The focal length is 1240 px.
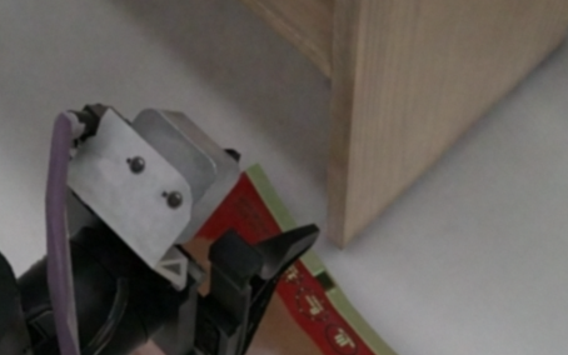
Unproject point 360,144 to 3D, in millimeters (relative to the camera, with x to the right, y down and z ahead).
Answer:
(38, -17, 630)

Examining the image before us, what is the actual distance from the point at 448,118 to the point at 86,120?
31.8cm

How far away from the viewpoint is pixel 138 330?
0.519 metres

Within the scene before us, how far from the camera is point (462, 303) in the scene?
74.4 cm

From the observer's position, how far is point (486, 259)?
2.475 ft

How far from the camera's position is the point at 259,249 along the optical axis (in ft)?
1.794

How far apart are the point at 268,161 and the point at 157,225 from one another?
33.3 cm

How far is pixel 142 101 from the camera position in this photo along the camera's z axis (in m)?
0.800

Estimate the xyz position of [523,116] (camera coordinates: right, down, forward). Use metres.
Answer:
(0.148, -0.037, 0.791)

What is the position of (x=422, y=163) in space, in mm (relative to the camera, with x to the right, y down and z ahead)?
(82, -8, 754)

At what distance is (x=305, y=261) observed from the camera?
72.0 centimetres

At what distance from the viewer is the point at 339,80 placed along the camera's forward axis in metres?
0.568

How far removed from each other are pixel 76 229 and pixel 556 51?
38.5 cm

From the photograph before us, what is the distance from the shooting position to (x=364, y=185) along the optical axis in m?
0.691

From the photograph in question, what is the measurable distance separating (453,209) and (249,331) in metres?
0.223

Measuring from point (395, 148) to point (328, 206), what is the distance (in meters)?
0.056

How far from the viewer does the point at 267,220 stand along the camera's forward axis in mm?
726

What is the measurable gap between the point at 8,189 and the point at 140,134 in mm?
342
